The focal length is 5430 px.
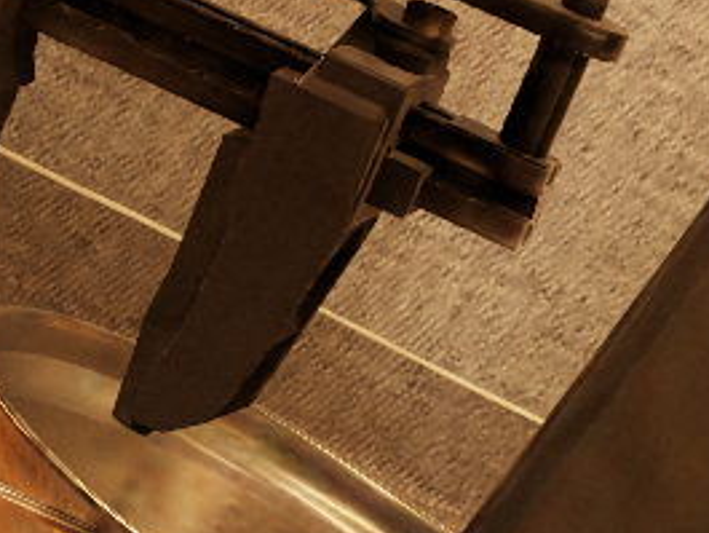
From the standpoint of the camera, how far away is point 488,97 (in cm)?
83.4

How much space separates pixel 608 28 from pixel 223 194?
0.159 feet

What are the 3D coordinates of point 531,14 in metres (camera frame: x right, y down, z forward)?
(0.020, -0.029, 0.623)

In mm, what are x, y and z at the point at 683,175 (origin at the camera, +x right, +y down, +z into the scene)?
(52, -14, 858)

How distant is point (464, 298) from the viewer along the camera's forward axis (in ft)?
2.78

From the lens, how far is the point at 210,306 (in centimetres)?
62.9

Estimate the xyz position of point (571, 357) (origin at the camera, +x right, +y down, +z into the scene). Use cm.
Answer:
(3.4, 1.4, 86.3)

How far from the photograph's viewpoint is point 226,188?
628 millimetres

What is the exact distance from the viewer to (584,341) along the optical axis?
2.830 feet

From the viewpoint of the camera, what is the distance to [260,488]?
0.68m

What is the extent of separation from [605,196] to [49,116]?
101 millimetres

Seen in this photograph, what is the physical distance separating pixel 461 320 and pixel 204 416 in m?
0.22

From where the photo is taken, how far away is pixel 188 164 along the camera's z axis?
81.3cm

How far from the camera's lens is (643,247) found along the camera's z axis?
86.0cm

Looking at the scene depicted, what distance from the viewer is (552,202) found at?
84.8 centimetres
